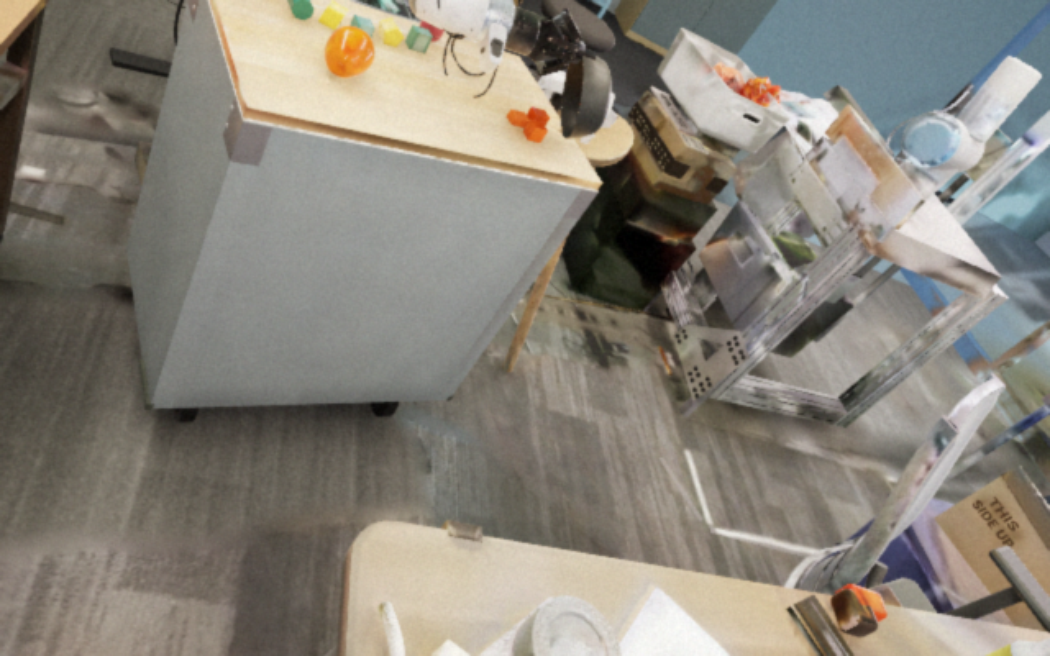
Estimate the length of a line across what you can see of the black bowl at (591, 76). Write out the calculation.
Real size ≈ 14.3 cm
Opposite edges: (586, 57), (586, 136)
Apparent size = 136 − 57 = 79 px
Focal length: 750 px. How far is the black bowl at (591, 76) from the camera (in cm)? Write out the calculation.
Depth = focal length × real size ÷ apparent size = 750 × 14.3 ÷ 79 = 135.8 cm
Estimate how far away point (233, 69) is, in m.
1.130
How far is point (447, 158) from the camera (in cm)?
129.7
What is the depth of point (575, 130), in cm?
143.2
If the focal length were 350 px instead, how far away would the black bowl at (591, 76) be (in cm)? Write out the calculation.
Depth = focal length × real size ÷ apparent size = 350 × 14.3 ÷ 79 = 63.4 cm
